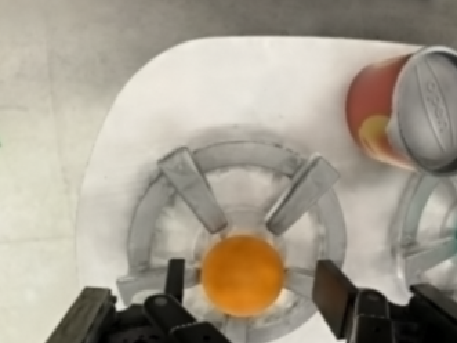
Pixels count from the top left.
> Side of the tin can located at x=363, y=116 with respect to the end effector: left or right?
I'd say right.
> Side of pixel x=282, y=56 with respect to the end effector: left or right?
I'd say right.
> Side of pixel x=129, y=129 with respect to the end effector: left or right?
I'd say left.
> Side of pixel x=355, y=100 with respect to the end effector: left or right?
I'd say right.
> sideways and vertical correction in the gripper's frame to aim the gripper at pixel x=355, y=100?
Move the gripper 0.064 metres right and 0.084 metres up.
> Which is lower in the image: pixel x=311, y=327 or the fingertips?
Pixel x=311, y=327 is lower in the image.
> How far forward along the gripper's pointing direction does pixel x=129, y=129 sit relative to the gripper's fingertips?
Around 0.048 metres to go.
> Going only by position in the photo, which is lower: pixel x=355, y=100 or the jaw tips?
In the photo, the jaw tips appear lower than pixel x=355, y=100.
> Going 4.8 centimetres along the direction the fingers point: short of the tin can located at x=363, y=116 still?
No.
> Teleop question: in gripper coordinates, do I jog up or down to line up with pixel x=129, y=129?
For pointing at pixel x=129, y=129, the required vertical shift in the tool frame is up.
